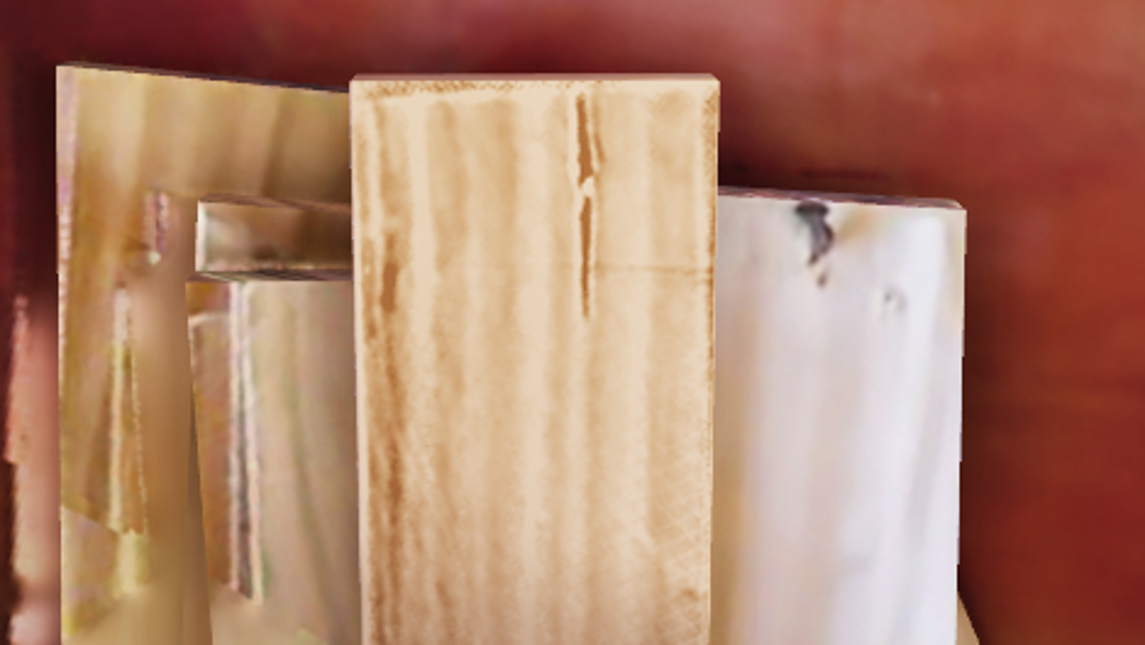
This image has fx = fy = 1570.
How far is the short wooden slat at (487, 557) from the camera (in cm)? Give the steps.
Physical span ≈ 4.5 cm
Edge pixels: (359, 557), (710, 557)
Span in pixels = 710 − 359 = 351 px
Distance = focal length × physical span ÷ span in pixels = 1570 × 4.5 ÷ 351 = 20.1 cm
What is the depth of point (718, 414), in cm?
21.2
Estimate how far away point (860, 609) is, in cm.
21.6
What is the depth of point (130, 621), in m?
0.225
